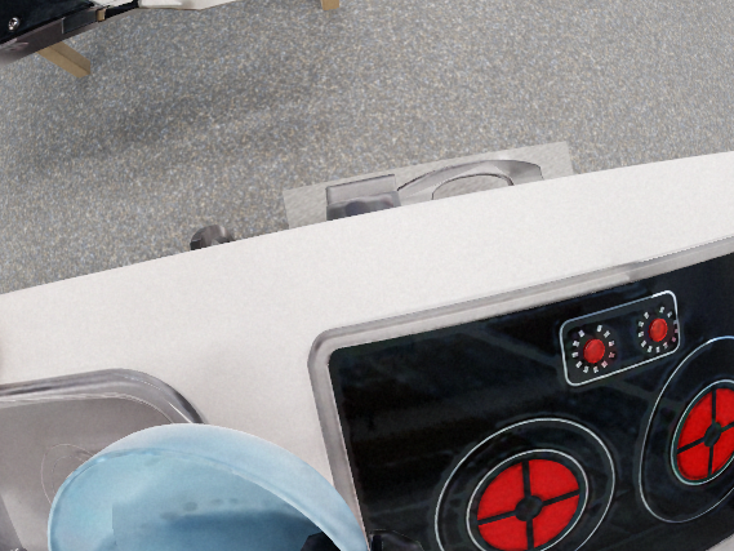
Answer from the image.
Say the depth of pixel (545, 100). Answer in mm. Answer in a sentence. I'd estimate 761 mm.
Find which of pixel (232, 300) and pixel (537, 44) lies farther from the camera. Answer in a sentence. The farther one is pixel (537, 44).
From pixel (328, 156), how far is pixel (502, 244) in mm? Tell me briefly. Roughly 585 mm.
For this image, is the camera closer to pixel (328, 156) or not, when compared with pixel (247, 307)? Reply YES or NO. NO.
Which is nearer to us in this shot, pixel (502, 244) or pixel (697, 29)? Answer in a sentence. That would be pixel (502, 244).
